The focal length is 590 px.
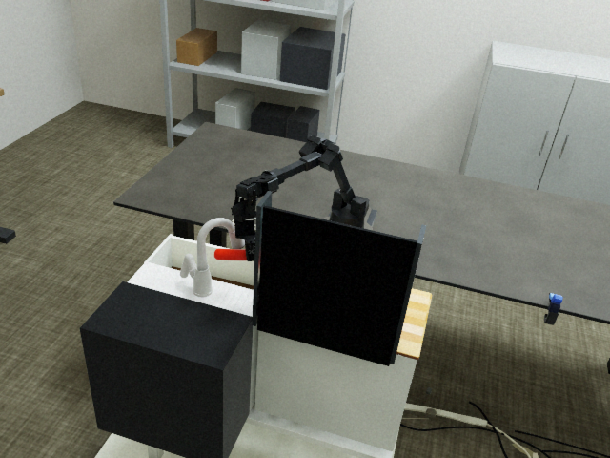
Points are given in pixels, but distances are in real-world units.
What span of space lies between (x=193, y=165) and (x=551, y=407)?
1.618m

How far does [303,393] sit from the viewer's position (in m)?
1.560

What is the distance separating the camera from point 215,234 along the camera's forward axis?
2620 mm

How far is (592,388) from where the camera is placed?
2323mm

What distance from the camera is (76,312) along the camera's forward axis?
96.26 inches

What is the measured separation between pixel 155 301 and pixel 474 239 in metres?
1.021

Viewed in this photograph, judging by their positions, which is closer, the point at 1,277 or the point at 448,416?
the point at 448,416

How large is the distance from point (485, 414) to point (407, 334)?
3.111 ft

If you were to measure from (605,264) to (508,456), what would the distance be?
2.431ft

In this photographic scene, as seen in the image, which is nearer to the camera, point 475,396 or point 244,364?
point 244,364

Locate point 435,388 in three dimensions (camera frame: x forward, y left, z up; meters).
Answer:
(2.258, -0.499, -0.612)

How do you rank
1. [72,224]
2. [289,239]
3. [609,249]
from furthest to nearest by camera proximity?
[72,224] → [609,249] → [289,239]

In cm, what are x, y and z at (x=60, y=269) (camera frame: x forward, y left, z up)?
(266.5, 110.6, -18.3)

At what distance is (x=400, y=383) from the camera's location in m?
1.436

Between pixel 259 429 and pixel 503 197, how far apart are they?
1191 millimetres

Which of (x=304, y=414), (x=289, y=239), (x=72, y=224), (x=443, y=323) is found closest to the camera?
(x=289, y=239)

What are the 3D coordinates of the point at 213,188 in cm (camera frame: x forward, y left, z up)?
(201.6, 31.2, 13.9)

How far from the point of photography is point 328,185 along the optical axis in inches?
82.53

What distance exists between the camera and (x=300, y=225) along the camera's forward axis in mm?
1224

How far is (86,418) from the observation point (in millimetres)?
2022

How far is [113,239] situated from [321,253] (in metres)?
1.903

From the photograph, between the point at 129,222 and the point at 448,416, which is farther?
the point at 129,222

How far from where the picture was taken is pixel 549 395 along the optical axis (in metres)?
2.276
